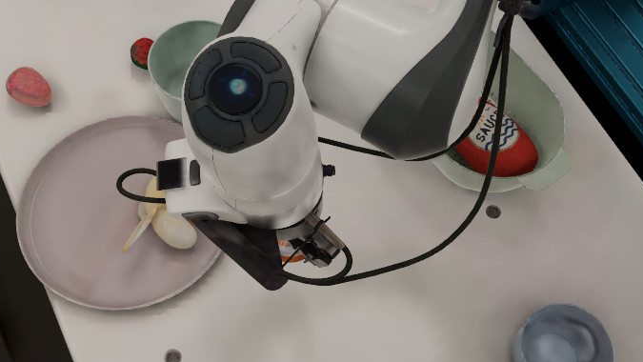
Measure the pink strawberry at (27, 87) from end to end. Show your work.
Physical size ≈ 5.6 cm
Opposite edges: (12, 72), (44, 104)
Size in the image = √((44 - 12)² + (104 - 72)²) = 45 px
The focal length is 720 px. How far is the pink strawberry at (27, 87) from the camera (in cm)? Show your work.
Depth = focal length × physical size / size in the image = 720 × 5.6 / 45 = 89.6 cm
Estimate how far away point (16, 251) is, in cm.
148.8
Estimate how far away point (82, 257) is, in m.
0.88
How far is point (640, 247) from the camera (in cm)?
94.3
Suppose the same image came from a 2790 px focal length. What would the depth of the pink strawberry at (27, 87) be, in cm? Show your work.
Depth = focal length × physical size / size in the image = 2790 × 5.6 / 45 = 347.2 cm
